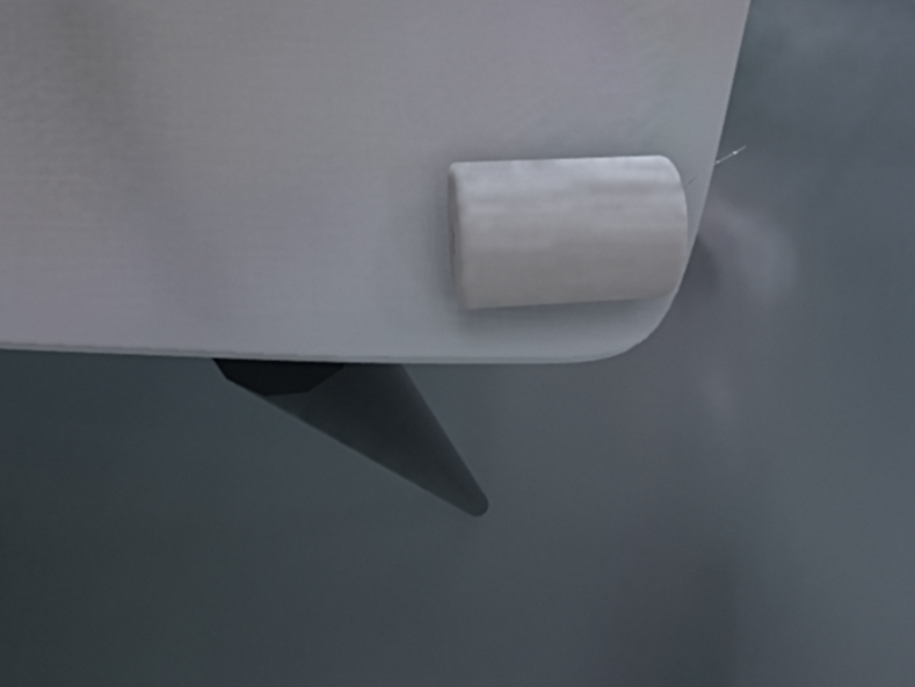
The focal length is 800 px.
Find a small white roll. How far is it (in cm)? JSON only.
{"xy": [602, 218], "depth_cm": 21.0}
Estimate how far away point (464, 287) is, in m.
0.212
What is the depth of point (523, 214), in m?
0.207
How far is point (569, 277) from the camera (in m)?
0.215
